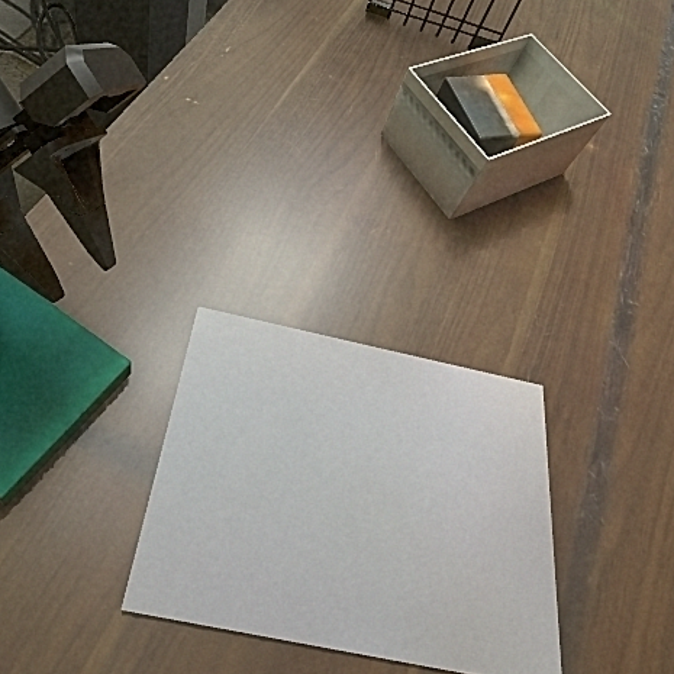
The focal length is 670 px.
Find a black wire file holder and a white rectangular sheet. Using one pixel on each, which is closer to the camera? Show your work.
Black wire file holder: pixel (383, 7), depth ≈ 71.8 cm
White rectangular sheet: pixel (344, 529), depth ≈ 44.4 cm
Depths: 44.4 < 71.8
Closer to the camera: white rectangular sheet
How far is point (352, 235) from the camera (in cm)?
57.5
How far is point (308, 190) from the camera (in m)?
0.59
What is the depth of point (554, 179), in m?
0.66
